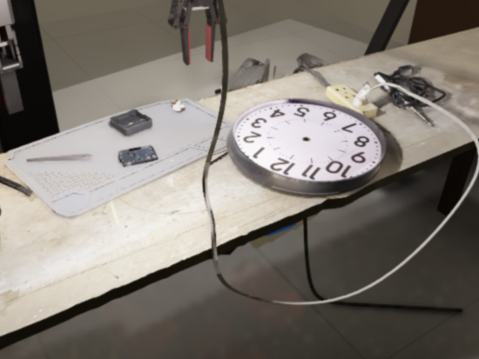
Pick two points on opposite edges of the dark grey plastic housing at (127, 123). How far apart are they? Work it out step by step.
Actual span ≈ 6.2 cm
Opposite edges: (115, 128), (147, 116)
Span in the image = √((147 - 115)² + (128 - 116)²) = 34 px
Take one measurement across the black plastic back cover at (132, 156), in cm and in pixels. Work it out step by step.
Actual span ≈ 6.1 cm
Opposite edges: (119, 159), (155, 152)
Span in the image = √((155 - 119)² + (159 - 152)²) = 37 px
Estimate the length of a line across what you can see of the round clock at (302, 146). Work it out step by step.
Actual span ≈ 24.8 cm
Opposite edges: (228, 134), (383, 159)
Span in the image = √((383 - 228)² + (159 - 134)²) = 157 px
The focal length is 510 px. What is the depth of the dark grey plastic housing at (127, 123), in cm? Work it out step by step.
Depth = focal length · actual span / span in the image = 510 · 6.2 / 34 = 93.0 cm
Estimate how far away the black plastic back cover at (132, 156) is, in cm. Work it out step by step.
Depth = focal length · actual span / span in the image = 510 · 6.1 / 37 = 84.1 cm
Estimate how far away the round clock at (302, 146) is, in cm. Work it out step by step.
Depth = focal length · actual span / span in the image = 510 · 24.8 / 157 = 80.6 cm
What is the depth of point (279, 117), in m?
0.891
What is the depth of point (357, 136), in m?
0.850
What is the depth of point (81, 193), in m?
0.740
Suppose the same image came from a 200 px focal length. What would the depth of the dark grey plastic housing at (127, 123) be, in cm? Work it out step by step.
Depth = focal length · actual span / span in the image = 200 · 6.2 / 34 = 36.5 cm
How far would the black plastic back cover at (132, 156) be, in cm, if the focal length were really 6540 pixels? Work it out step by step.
Depth = focal length · actual span / span in the image = 6540 · 6.1 / 37 = 1078.2 cm
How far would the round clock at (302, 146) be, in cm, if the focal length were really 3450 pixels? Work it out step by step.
Depth = focal length · actual span / span in the image = 3450 · 24.8 / 157 = 545.0 cm
